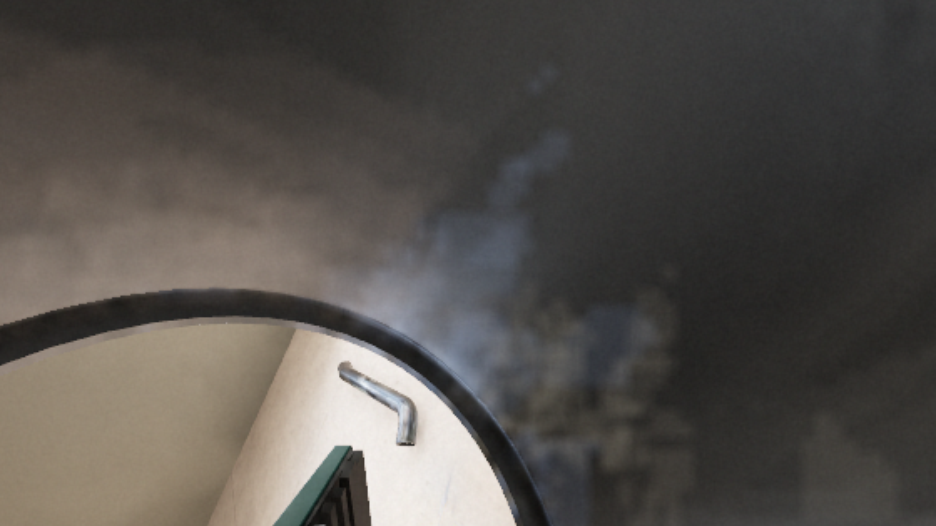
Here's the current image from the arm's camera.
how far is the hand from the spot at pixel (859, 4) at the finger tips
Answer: 5.0 in
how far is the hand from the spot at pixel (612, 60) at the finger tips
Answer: 3.9 in
